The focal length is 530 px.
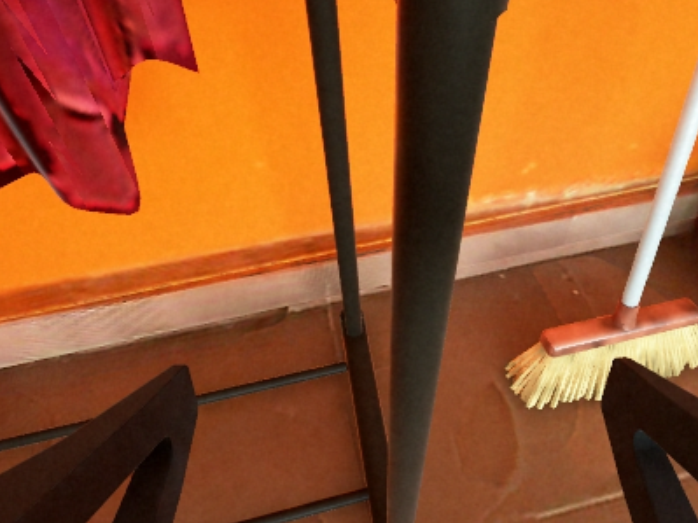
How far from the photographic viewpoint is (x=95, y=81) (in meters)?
0.383

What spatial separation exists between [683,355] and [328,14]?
64.8 cm

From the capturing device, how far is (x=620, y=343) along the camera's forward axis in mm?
668

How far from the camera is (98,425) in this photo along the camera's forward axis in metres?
0.088

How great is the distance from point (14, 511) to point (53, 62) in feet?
1.155

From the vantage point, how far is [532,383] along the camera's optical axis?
683 millimetres

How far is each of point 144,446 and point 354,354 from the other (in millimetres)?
637

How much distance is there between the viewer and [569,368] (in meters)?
0.671

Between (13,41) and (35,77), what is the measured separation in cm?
2.5

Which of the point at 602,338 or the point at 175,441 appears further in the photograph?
the point at 602,338

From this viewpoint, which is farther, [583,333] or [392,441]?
[583,333]

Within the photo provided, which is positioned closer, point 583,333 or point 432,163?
point 432,163

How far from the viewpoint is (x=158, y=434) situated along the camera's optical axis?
10.0 centimetres

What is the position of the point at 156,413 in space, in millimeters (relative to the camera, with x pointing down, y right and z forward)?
(28, -35, 99)

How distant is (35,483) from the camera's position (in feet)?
0.237

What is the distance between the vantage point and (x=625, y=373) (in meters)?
0.101

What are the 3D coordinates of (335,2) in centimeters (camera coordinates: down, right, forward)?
(-18.2, -0.9, 37.6)
